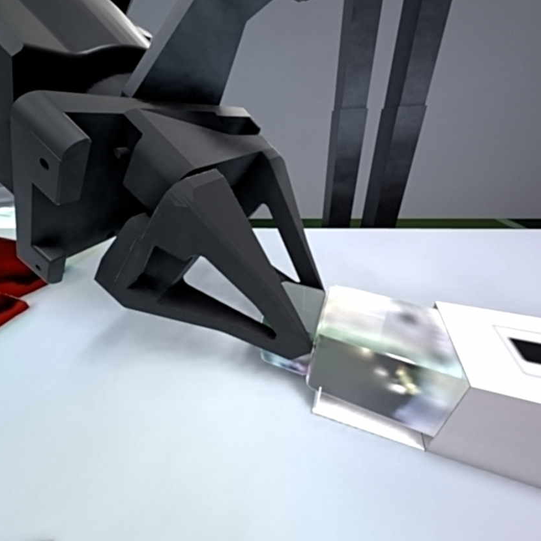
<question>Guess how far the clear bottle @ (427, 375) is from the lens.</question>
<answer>about 8.3 centimetres</answer>
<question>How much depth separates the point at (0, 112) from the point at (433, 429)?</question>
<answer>about 3.1 centimetres</answer>
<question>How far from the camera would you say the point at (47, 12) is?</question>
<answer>about 6.2 centimetres</answer>
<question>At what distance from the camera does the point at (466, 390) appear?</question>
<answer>about 8.0 centimetres</answer>
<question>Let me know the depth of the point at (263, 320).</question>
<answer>about 10.3 centimetres</answer>
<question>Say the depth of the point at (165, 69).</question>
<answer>about 6.3 centimetres</answer>
